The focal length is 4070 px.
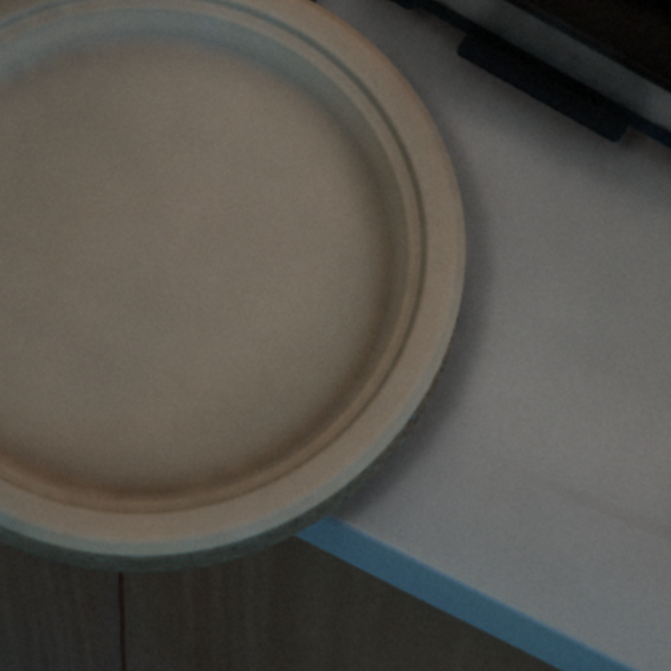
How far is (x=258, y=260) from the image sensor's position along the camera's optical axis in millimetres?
1415

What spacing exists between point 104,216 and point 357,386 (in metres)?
0.110

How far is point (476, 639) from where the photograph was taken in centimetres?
150.1

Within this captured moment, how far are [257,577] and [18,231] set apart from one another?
0.703 feet

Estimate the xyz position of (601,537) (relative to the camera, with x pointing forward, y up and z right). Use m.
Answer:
(1.403, -0.069, 0.091)

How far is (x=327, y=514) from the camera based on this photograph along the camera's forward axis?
1388mm

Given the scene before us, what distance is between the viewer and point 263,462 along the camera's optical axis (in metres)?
1.387

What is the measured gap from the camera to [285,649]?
1.630m

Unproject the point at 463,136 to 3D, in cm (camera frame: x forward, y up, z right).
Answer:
(145.7, 7.1, 4.6)

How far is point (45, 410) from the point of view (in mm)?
1393

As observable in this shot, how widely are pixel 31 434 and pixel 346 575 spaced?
0.565ft

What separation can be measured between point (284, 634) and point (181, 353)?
243 millimetres

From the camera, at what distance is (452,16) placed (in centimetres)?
145.9

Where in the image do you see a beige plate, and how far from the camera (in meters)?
(23, 269), 1.411 meters

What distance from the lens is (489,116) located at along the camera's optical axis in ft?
4.792
